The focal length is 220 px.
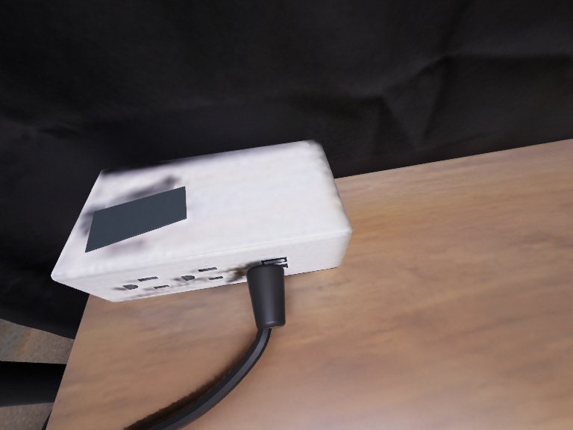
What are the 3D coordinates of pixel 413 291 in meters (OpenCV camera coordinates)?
(0.074, 0.045, 0.131)

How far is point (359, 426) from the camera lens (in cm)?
10.1

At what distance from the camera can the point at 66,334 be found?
217 mm

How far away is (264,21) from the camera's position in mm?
99

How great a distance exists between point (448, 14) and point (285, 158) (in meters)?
0.096

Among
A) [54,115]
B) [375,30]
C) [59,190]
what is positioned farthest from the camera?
[59,190]

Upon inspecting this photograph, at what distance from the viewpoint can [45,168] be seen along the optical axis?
0.462 ft

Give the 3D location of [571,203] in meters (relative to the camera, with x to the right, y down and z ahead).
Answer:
(0.198, -0.008, 0.156)

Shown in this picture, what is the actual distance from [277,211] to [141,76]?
3.75 inches

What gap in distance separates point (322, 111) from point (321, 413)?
162 mm

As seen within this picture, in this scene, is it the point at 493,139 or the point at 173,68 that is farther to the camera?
the point at 493,139

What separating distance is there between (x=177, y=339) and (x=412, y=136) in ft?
0.679

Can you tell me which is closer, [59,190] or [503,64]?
[503,64]

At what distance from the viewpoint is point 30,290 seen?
0.573 feet

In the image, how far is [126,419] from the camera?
0.107 meters

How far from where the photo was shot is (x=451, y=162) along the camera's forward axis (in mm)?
184

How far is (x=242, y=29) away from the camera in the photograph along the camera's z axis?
3.96 inches
